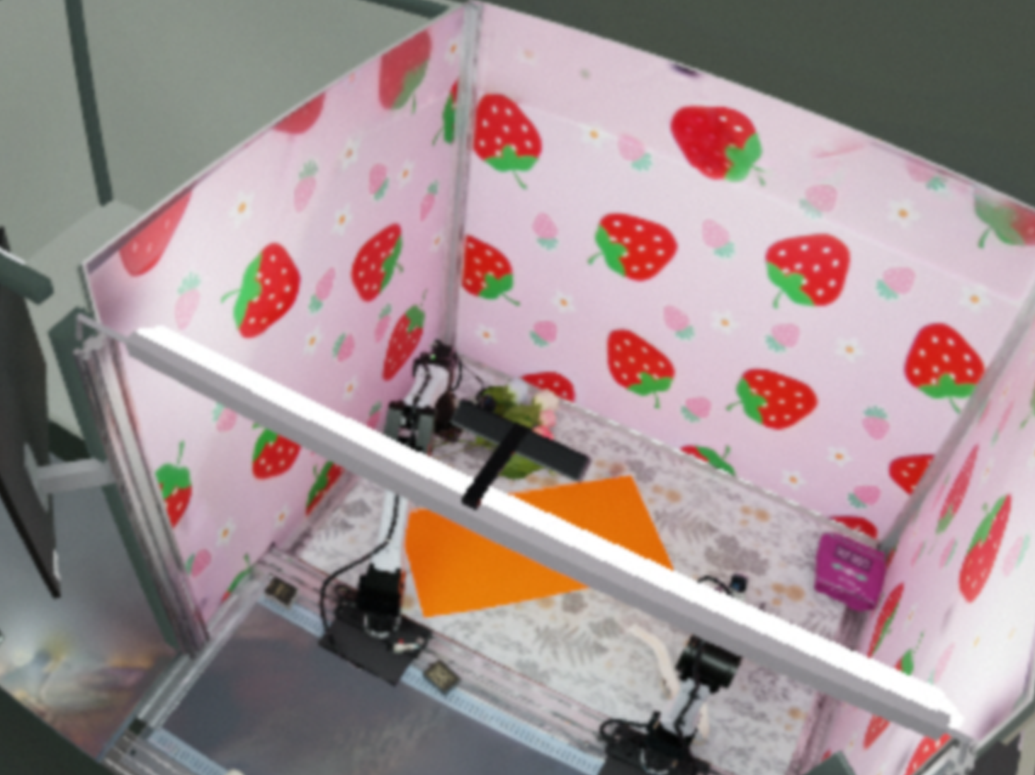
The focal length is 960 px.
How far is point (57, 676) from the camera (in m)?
1.671
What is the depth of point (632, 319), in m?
2.164
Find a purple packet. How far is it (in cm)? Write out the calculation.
Location: (851, 579)
Edges: (813, 557), (883, 587)
Size in the image = √((883 - 813)² + (587 - 557)²) = 76 px
True size ≈ 17.7 cm
Depth = focal length × true size / size in the image = 960 × 17.7 / 76 = 223.6 cm
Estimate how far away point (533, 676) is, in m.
1.880
